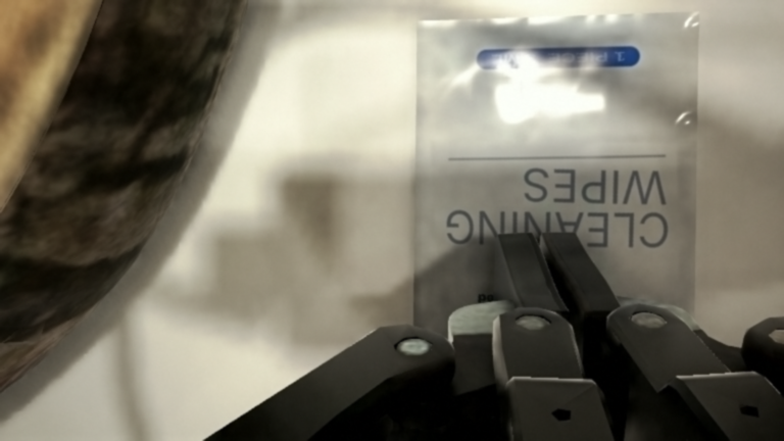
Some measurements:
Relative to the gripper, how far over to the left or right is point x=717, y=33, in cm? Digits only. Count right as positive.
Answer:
+4
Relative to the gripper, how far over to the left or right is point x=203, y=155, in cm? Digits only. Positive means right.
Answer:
-7
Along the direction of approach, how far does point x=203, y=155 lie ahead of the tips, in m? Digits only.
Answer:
0.02
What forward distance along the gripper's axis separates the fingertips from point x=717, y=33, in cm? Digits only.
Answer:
1
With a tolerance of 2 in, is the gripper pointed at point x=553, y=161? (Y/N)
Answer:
Y
